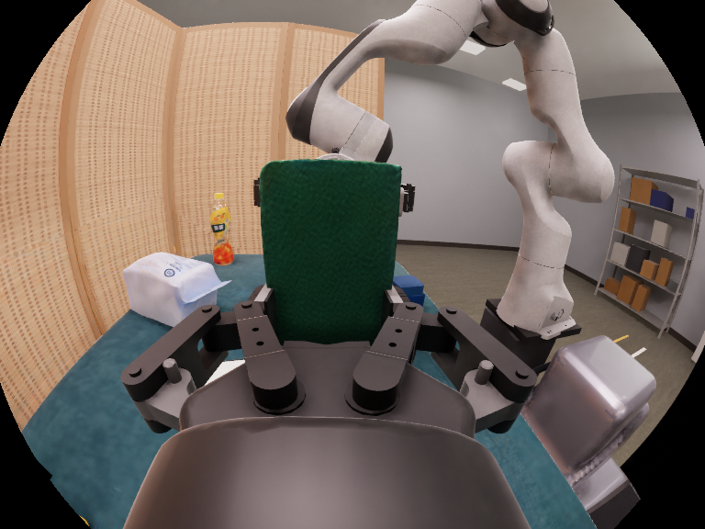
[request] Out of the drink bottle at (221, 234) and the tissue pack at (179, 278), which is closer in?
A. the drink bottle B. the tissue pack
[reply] B
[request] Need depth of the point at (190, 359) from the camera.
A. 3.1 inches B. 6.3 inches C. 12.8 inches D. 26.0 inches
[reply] A
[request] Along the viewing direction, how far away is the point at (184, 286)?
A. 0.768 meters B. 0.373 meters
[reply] B
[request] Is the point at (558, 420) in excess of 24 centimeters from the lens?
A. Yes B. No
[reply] A
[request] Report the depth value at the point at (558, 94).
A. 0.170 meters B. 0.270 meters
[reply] B
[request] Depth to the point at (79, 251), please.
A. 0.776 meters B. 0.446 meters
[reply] B
